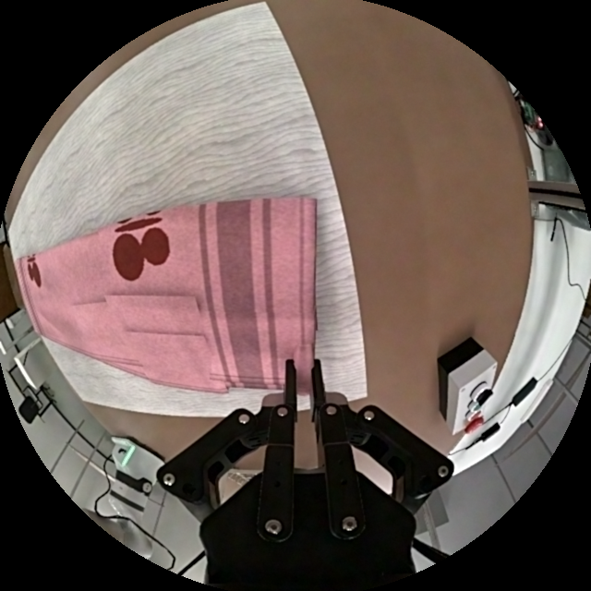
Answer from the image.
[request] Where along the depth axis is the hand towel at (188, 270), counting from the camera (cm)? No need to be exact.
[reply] 11 centimeters
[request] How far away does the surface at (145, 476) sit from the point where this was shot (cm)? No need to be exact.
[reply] 32 centimeters
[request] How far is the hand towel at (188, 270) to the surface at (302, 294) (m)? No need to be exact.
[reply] 0.07 meters
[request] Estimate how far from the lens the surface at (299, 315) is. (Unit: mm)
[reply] 123 millimeters
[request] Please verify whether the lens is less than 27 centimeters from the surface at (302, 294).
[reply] yes
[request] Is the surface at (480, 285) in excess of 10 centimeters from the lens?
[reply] yes
